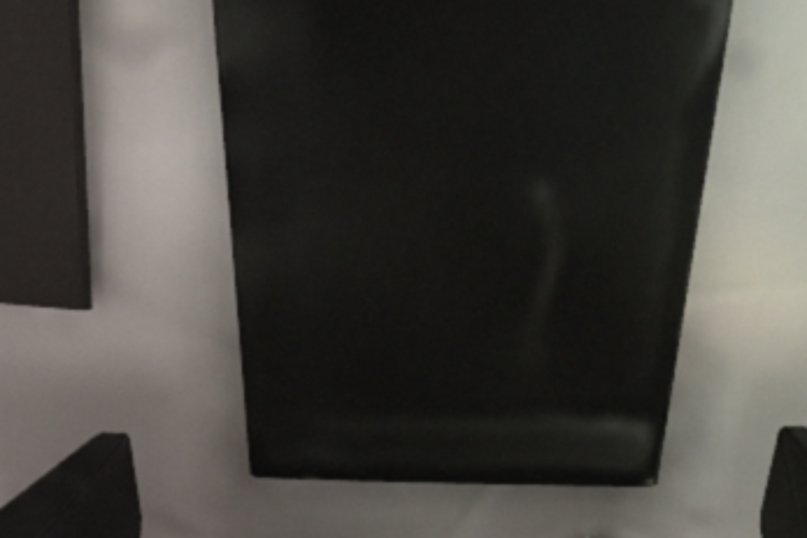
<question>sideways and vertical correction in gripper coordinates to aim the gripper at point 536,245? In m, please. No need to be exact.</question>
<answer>right 0.01 m and up 0.02 m</answer>
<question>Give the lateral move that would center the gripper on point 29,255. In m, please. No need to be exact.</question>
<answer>left 0.04 m</answer>
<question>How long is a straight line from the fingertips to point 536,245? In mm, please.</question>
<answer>about 26 mm</answer>
